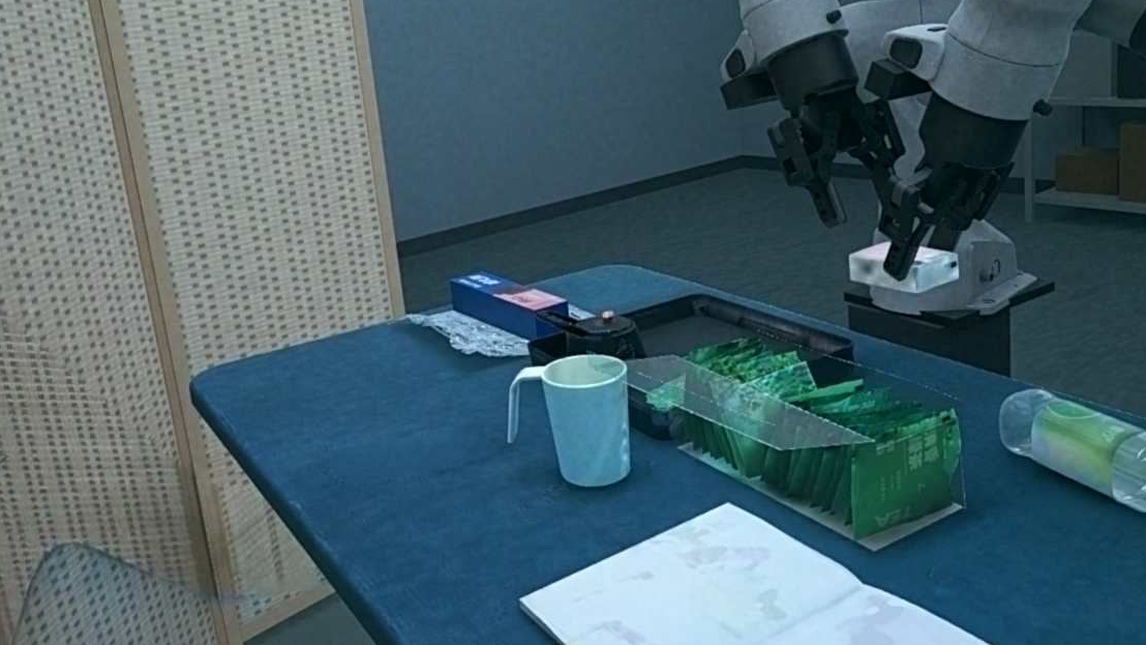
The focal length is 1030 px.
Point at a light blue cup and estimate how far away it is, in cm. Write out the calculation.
Position in the image: (592, 451)
Endpoints: (568, 357), (568, 481)
Size in pixels = 481 - 357 = 124 px
Real size: about 11.3 cm
Distance from the camera = focal length * real size / size in pixels = 1030 * 11.3 / 124 = 93.9 cm
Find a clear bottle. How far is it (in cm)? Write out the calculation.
Position in the image: (1059, 428)
Endpoints: (1075, 480), (1102, 413)
Size in pixels = sqrt((1102 - 1075)^2 + (480 - 413)^2) = 72 px
Real size: about 6.0 cm
Distance from the camera = focal length * real size / size in pixels = 1030 * 6.0 / 72 = 85.8 cm
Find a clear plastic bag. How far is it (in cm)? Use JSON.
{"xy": [457, 325], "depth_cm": 136.7}
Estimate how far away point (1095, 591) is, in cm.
71.0
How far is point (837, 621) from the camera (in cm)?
70.0
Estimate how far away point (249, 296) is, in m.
1.896
